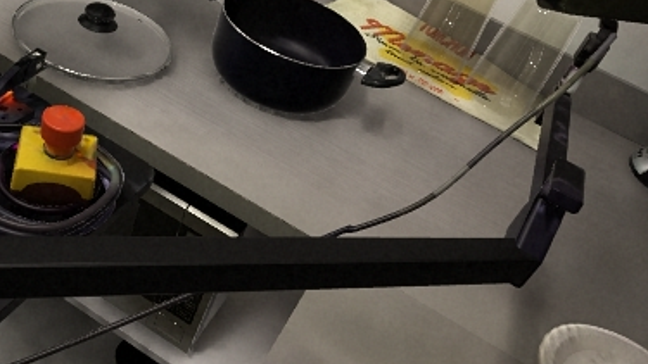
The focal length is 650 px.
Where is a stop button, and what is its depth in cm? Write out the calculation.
Location: (63, 144)
Edge pixels: (17, 152), (96, 166)
Span in the image = sqrt((96 - 17)^2 + (166 - 152)^2) = 80 px
Real span ≈ 7.7 cm
Distance = focal length * real span / span in the image = 650 * 7.7 / 80 = 62.6 cm
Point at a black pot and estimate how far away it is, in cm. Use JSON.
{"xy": [301, 33], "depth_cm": 116.8}
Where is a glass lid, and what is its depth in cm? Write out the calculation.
Location: (109, 50)
Edge pixels: (12, 19), (170, 58)
Span in the image = sqrt((170 - 12)^2 + (58 - 19)^2) = 163 px
Real span ≈ 24.3 cm
Distance = focal length * real span / span in the image = 650 * 24.3 / 163 = 96.9 cm
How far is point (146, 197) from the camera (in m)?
0.98
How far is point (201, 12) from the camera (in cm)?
120.6
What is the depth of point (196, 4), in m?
1.23
